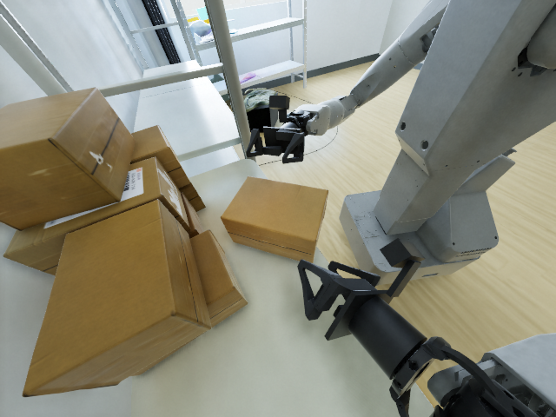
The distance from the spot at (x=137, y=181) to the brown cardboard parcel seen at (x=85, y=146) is 0.076 metres.
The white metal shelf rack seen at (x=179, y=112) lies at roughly 0.833 metres from the camera.
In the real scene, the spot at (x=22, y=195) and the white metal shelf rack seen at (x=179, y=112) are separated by 0.746 metres, point to point.
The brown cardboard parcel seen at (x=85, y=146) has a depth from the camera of 0.243 metres.
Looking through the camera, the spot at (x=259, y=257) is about 0.415 metres away.
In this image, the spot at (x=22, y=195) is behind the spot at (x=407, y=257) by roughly 0.034 metres.
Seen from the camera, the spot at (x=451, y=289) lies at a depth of 0.997 metres.
